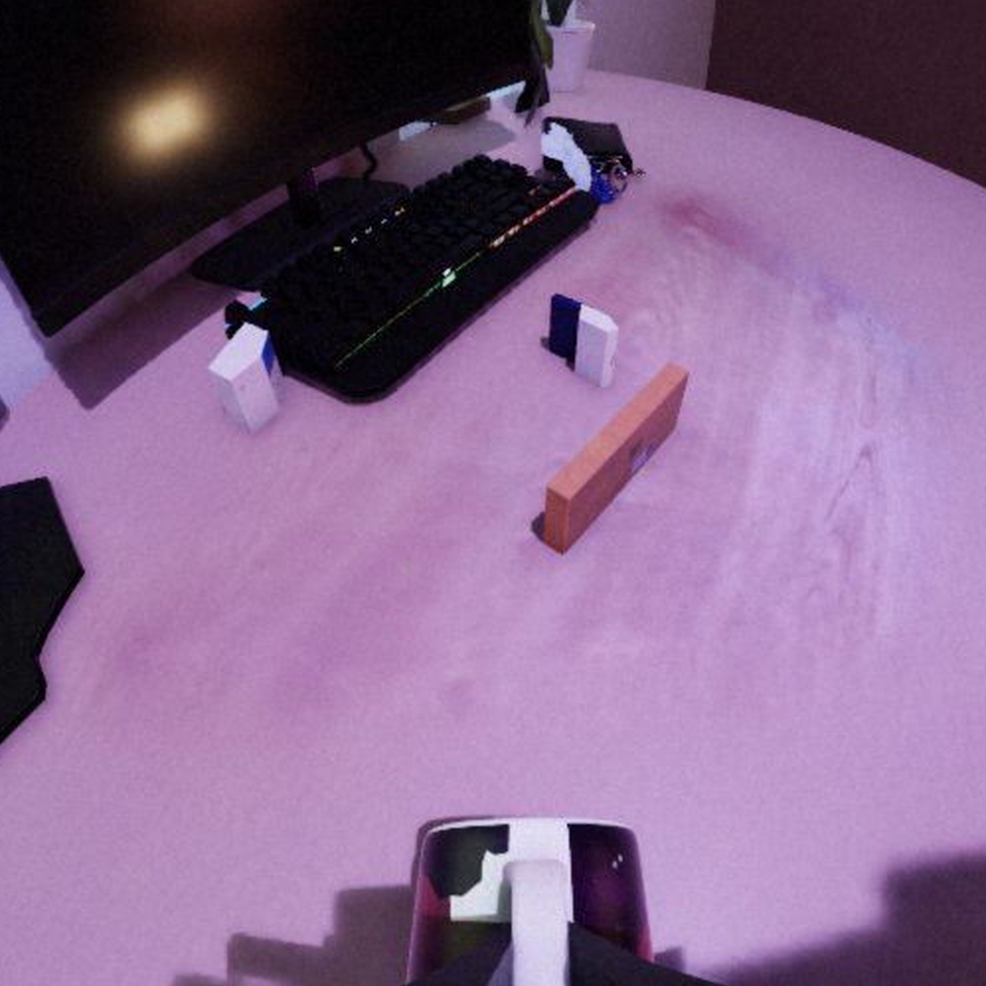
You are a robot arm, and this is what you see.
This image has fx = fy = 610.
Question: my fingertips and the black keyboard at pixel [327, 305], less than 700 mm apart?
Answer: yes

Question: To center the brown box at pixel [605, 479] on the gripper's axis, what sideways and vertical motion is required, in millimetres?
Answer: right by 43, up by 130

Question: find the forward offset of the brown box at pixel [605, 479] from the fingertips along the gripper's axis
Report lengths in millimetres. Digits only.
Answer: 176

